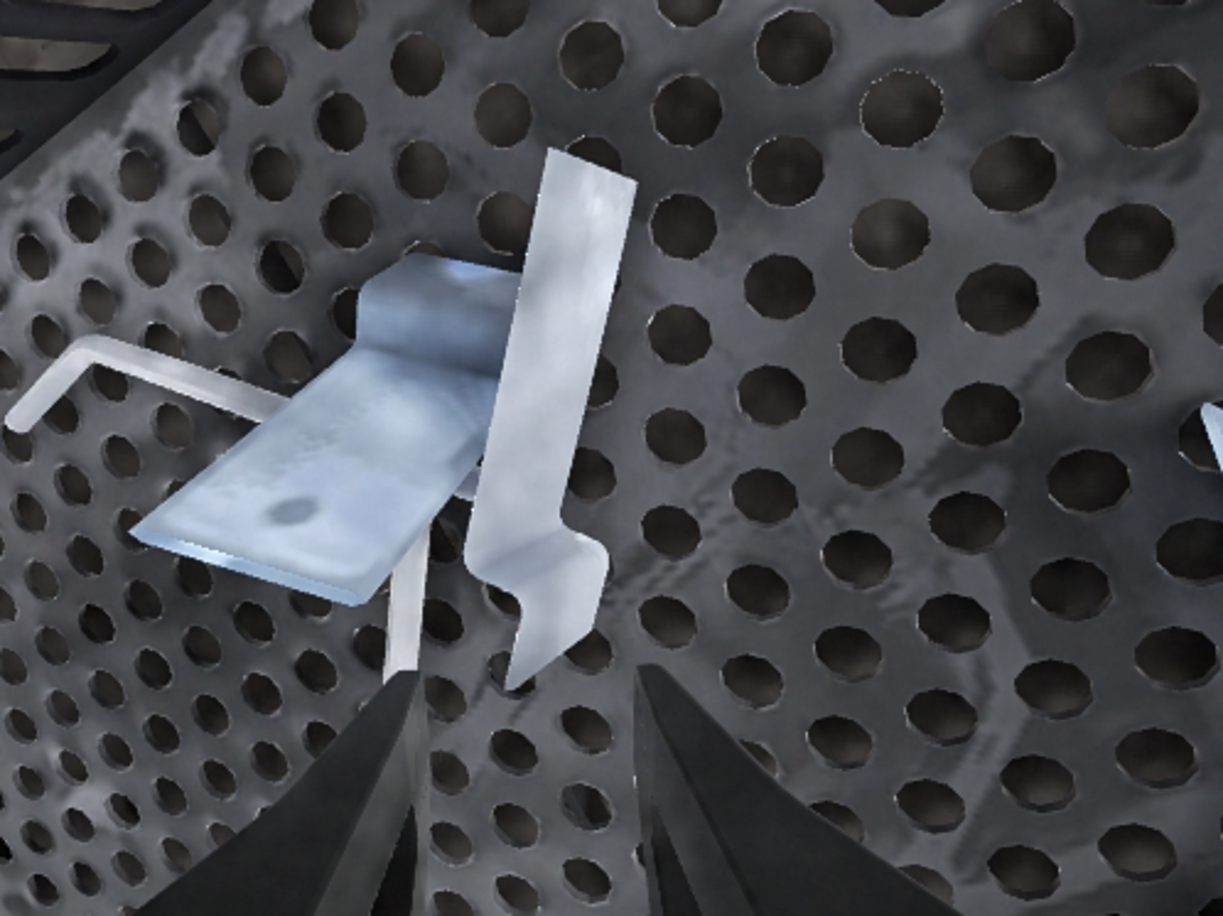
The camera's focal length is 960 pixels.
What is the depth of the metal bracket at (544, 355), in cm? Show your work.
Physical size ≈ 5.9 cm
Edges: (519, 684), (560, 152)
Size in the image = √((560 - 519)² + (684 - 152)²) = 534 px
Depth = focal length · physical size / size in the image = 960 · 5.9 / 534 = 10.6 cm
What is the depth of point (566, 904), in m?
0.165
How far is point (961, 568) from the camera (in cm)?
12.6
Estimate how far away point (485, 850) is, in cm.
16.8
